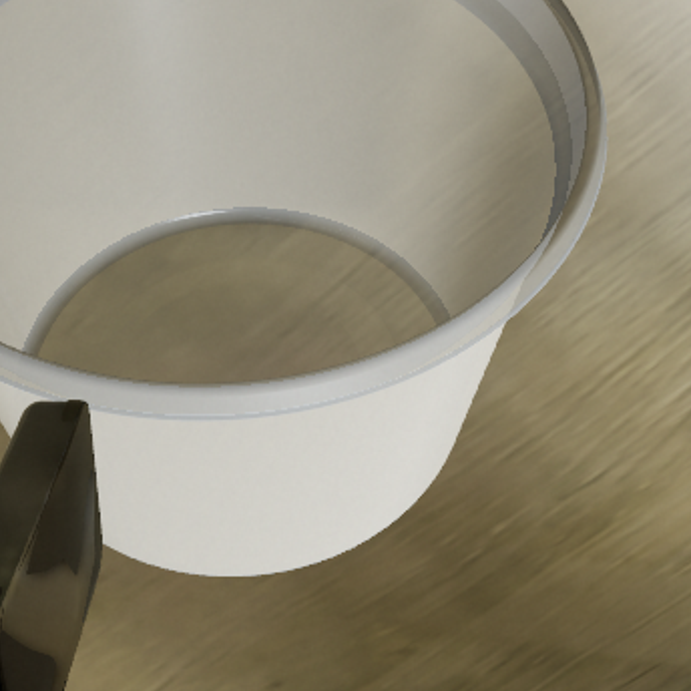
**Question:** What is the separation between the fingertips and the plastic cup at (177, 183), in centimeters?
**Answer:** approx 15.2 centimeters

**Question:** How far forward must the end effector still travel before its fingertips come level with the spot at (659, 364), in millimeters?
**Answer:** 160 millimeters in the pointing direction.

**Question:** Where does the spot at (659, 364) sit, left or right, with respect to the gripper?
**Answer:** Pretty sure it's right.

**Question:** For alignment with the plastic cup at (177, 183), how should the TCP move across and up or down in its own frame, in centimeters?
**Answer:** It's 5.2 centimeters to the left and 2.9 centimeters down in the gripper's frame.

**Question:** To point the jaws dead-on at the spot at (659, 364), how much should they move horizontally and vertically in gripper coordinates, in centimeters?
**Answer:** The alignment correction needed for the spot at (659, 364) in gripper coordinates is 5.2 centimeters to the right and 8.2 centimeters down.

